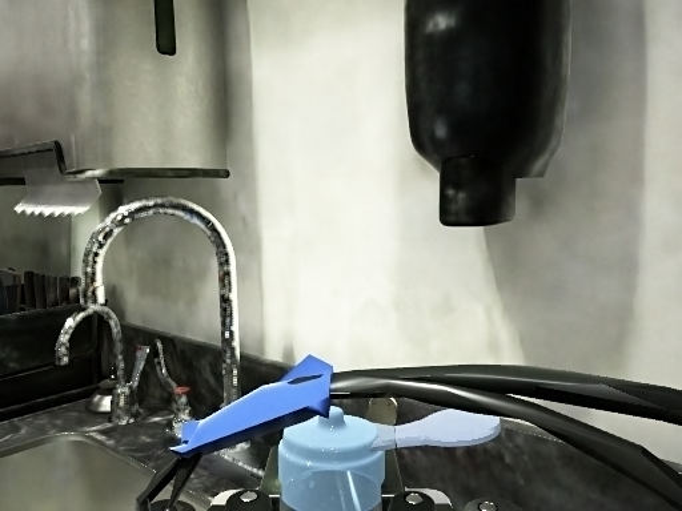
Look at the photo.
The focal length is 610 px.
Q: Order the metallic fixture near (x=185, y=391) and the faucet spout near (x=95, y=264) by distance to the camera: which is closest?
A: The faucet spout
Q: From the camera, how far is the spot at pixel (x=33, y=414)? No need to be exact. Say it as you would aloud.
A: Thirty-three inches
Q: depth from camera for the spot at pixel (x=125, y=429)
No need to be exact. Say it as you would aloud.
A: Thirty-one inches
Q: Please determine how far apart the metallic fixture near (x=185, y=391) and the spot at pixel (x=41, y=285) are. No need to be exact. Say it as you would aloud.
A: Nineteen inches
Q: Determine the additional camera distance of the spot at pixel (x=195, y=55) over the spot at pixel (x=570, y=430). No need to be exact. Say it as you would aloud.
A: Twenty-three inches
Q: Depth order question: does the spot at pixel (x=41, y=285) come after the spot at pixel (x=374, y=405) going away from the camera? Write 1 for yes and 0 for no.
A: 1
